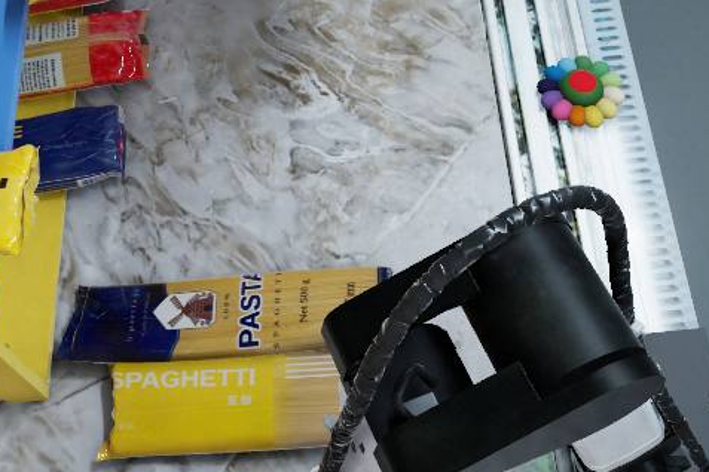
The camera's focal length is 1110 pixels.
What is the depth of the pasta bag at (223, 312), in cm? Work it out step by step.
Physical size ≈ 7.1 cm
Edges: (221, 277), (226, 359)
Apparent size = √((226 - 221)² + (359 - 277)²) = 82 px
Distance from the camera = focal length × physical size / apparent size = 1110 × 7.1 / 82 = 96.1 cm
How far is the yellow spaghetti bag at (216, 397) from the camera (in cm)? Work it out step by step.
Physical size ≈ 7.3 cm
Edges: (214, 359), (220, 452)
Apparent size = √((220 - 214)² + (452 - 359)²) = 93 px
Distance from the camera = focal length × physical size / apparent size = 1110 × 7.3 / 93 = 87.1 cm
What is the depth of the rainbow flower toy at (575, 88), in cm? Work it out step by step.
Physical size ≈ 6.9 cm
Edges: (545, 77), (618, 105)
Apparent size = √((618 - 545)² + (105 - 77)²) = 78 px
Distance from the camera = focal length × physical size / apparent size = 1110 × 6.9 / 78 = 98.2 cm
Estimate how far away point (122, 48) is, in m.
1.05
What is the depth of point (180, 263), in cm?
96.2
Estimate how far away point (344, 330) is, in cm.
49.6
